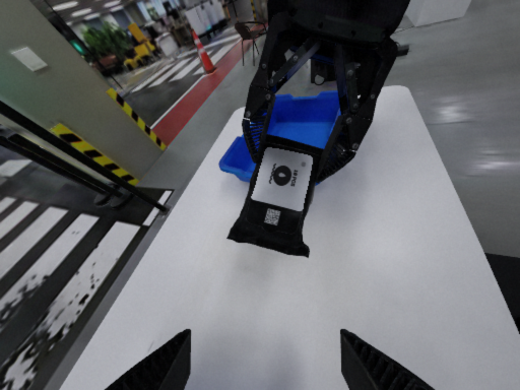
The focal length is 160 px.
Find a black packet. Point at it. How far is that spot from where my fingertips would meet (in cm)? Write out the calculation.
Where the fingertips would meet: pixel (265, 325), depth ≈ 11.2 cm
Black packet: pixel (284, 164), depth ≈ 16.7 cm
Forward = object depth − fingertip depth = 16.7 − 11.2 = 5.5 cm
Right of the fingertips ≈ 2.3 cm
Down from the fingertips ≈ -12.8 cm
Total distance = √(forward² + right² + down²) = √(5.5² + 2.3² + (-12.8)²) = 14.1 cm
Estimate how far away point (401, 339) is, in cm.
19.5
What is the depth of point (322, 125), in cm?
46.4
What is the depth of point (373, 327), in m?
0.207
